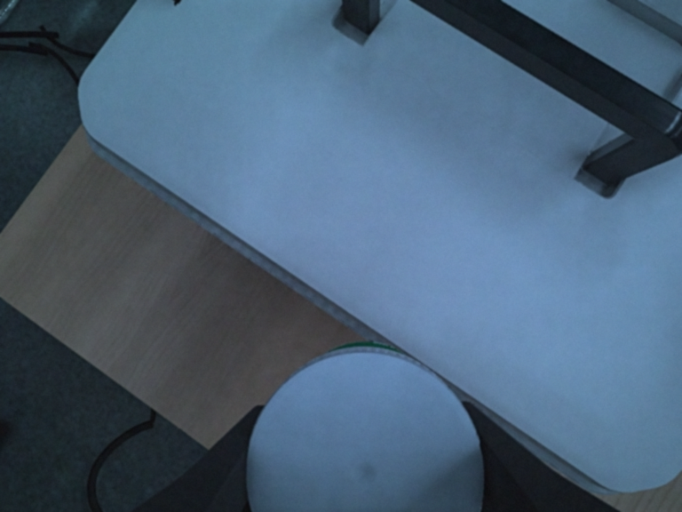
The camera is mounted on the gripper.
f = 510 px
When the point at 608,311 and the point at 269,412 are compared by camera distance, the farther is the point at 608,311.
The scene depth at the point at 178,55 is 17.4cm.
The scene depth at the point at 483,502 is 9.6cm.
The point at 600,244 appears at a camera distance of 16.3cm.
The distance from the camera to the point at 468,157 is 16.7cm.
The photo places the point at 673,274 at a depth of 16.1cm.
